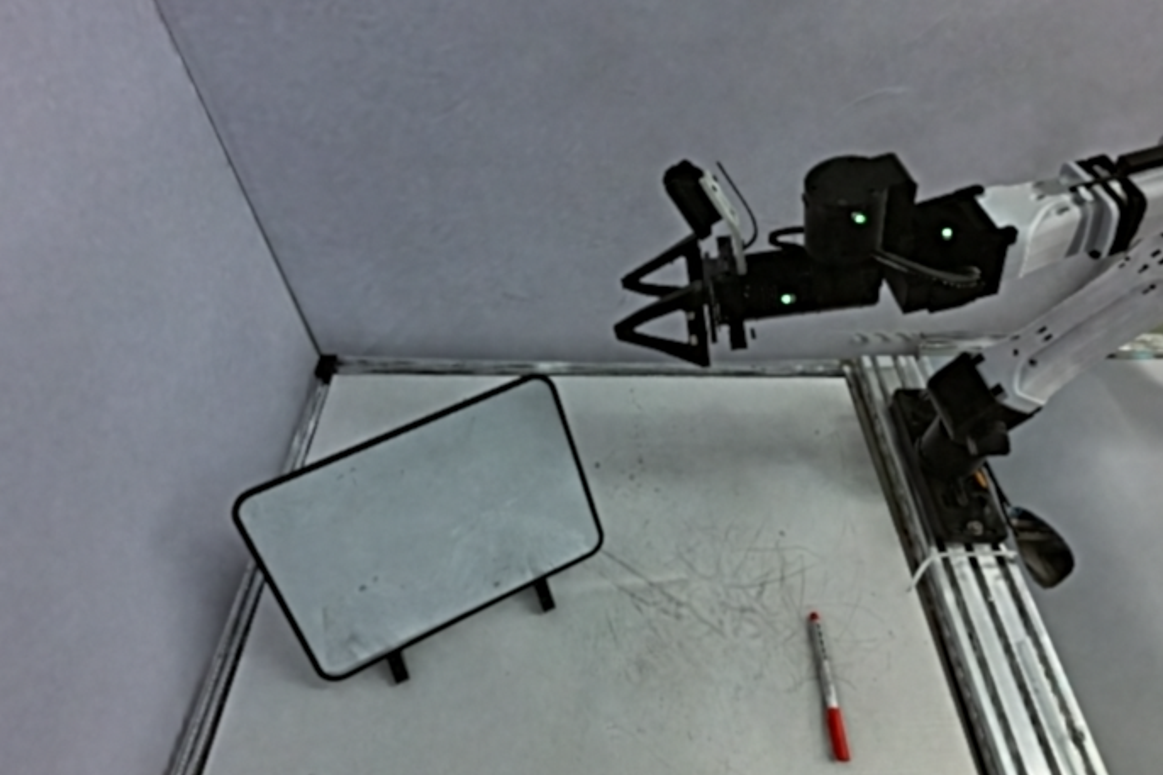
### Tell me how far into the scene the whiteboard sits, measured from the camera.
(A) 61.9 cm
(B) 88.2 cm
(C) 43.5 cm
A

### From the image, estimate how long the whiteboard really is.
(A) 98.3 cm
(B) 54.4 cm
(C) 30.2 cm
C

